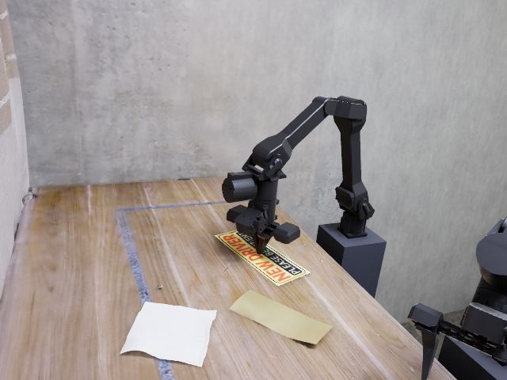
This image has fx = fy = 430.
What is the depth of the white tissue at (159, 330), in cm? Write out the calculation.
Physical size ≈ 14.5 cm
Edge pixels: (132, 326), (209, 338)
Apparent size = √((209 − 132)² + (338 − 326)²) = 78 px
Distance = focal length × physical size / apparent size = 430 × 14.5 / 78 = 79.9 cm
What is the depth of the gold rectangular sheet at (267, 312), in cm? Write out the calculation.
Physical size ≈ 18.8 cm
Edge pixels: (237, 299), (322, 337)
Apparent size = √((322 − 237)² + (337 − 299)²) = 93 px
Distance = focal length × physical size / apparent size = 430 × 18.8 / 93 = 86.9 cm
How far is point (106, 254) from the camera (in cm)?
102.1
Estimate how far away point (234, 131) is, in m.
1.543
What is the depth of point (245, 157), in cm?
159.3
